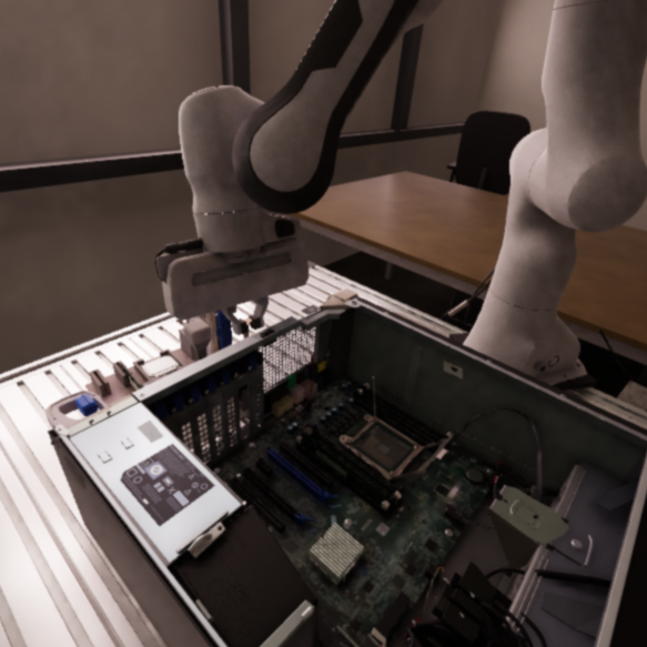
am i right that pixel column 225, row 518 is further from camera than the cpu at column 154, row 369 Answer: No.
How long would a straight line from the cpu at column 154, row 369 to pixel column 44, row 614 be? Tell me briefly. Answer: They're about 353 mm apart.
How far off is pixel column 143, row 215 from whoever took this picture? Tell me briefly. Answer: 1962 mm from the camera.
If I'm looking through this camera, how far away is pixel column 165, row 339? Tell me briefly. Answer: Approximately 787 mm.
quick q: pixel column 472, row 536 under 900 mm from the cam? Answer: Yes.
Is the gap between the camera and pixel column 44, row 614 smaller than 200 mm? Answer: No.
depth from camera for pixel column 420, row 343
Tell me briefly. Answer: Looks like 571 mm.
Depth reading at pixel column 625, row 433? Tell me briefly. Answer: Its depth is about 419 mm.
